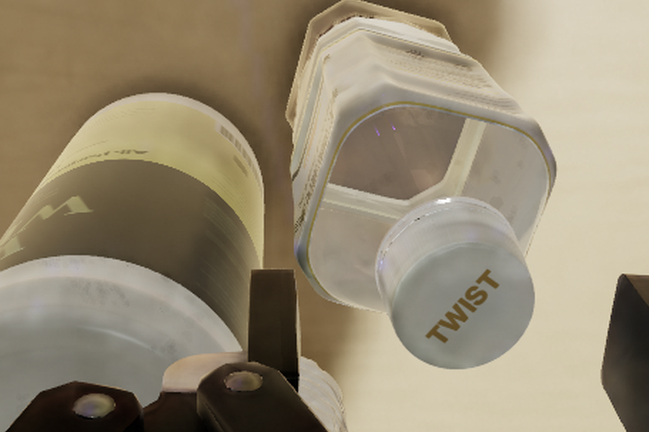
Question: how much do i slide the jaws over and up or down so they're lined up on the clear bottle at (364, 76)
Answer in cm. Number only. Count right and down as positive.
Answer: (-0.7, -1.9)

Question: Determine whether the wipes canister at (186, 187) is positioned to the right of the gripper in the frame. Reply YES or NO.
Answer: NO

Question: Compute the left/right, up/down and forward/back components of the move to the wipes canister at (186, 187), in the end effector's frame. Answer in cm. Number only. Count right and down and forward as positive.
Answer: (-5.7, 1.9, 12.6)

